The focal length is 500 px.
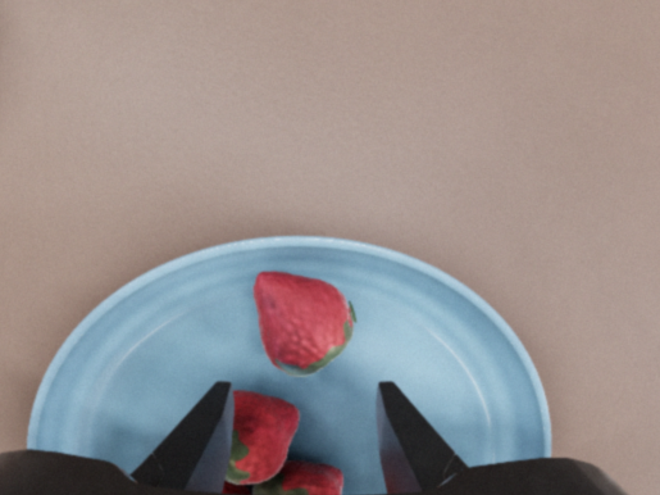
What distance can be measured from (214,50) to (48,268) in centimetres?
10.9

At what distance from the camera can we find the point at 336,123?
0.188m

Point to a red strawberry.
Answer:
(314, 339)

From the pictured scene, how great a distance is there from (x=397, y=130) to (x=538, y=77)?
7.2 centimetres

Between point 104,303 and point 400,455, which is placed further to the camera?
point 104,303

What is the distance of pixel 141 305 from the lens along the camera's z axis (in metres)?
0.163

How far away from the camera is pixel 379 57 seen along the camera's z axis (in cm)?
18.9

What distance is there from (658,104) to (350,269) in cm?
18.2

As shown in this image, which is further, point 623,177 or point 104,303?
point 623,177

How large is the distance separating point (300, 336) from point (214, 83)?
0.328 ft

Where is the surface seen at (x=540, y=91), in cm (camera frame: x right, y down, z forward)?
(9.4, -6.6, 20.0)

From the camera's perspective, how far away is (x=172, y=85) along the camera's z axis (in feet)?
0.585

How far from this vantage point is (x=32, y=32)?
16.8cm

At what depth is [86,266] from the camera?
17.8 centimetres

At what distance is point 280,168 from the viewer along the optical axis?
0.612ft

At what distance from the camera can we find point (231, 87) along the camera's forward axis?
182mm

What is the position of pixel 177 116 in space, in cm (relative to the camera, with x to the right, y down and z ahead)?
(-5.8, -4.9, 18.0)

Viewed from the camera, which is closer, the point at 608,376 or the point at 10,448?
the point at 10,448
